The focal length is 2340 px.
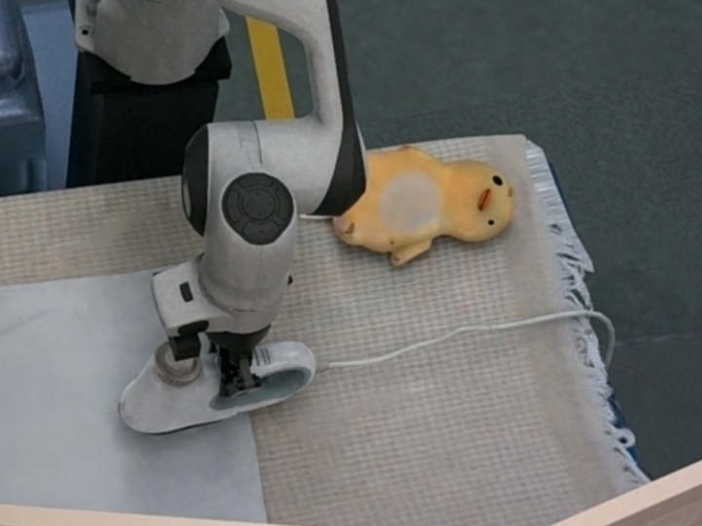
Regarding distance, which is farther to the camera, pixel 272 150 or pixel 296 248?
pixel 296 248

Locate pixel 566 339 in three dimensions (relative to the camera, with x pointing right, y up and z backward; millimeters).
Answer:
(250, -88, -2703)

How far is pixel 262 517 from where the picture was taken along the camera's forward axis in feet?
8.29

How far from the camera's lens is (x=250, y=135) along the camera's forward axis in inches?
89.87

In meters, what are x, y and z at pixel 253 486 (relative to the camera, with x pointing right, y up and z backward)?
(-0.105, -0.243, -2.544)

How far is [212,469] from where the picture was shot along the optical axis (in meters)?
2.55

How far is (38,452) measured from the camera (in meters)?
2.53

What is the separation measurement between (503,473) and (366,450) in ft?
0.51

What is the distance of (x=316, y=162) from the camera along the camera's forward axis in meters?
2.28

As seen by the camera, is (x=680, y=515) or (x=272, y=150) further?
(x=272, y=150)

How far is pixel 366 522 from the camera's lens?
254.5 cm

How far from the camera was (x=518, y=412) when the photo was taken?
2643 mm

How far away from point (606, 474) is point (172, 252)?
1.817 feet

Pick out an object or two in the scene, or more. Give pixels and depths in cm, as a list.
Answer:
- yellow plush toy (404, 203): 267.1 cm
- white steamer power cord (391, 354): 260.0 cm
- white handheld steamer (149, 407): 246.4 cm

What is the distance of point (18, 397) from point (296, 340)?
319 millimetres

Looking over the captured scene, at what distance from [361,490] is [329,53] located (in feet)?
1.82

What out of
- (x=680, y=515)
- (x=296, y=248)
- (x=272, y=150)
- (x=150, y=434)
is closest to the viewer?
(x=680, y=515)

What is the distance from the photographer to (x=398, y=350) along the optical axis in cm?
260.5
